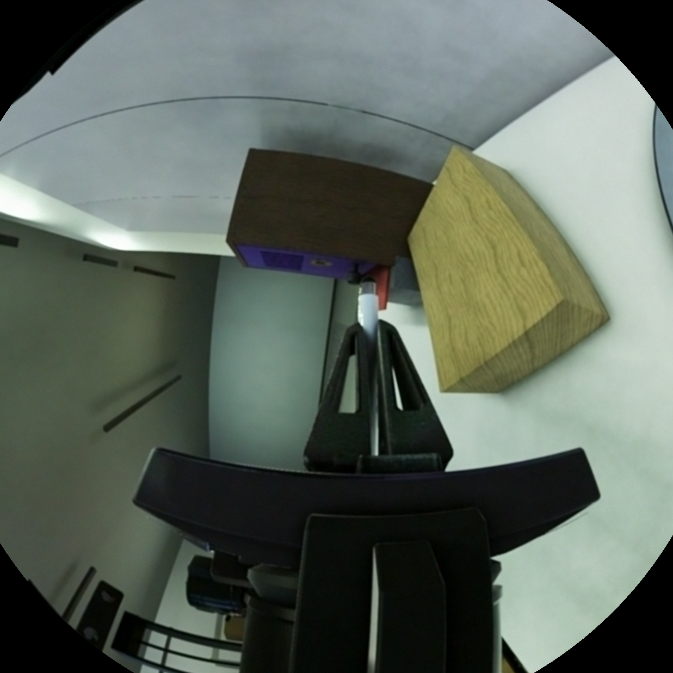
[request] Let me know the depth of the point at x=531, y=195. Reply in plain English.
[reply] By my estimate, the point at x=531, y=195 is 0.210 metres from the camera.
[request] Let me know the depth of the block at x=462, y=248. Reply in plain English.
[reply] By my estimate, the block at x=462, y=248 is 0.223 metres from the camera.
[request] Let me know the depth of the point at x=459, y=222. Reply in plain English.
[reply] By my estimate, the point at x=459, y=222 is 0.227 metres from the camera.
[request] Let me know the depth of the point at x=220, y=591. Reply in plain English.
[reply] By my estimate, the point at x=220, y=591 is 0.167 metres from the camera.
[request] Let me know the depth of the point at x=241, y=581. Reply in plain English.
[reply] By my estimate, the point at x=241, y=581 is 0.139 metres from the camera.
[request] Let me know the depth of the point at x=439, y=44. Reply in plain English.
[reply] By my estimate, the point at x=439, y=44 is 0.135 metres from the camera.
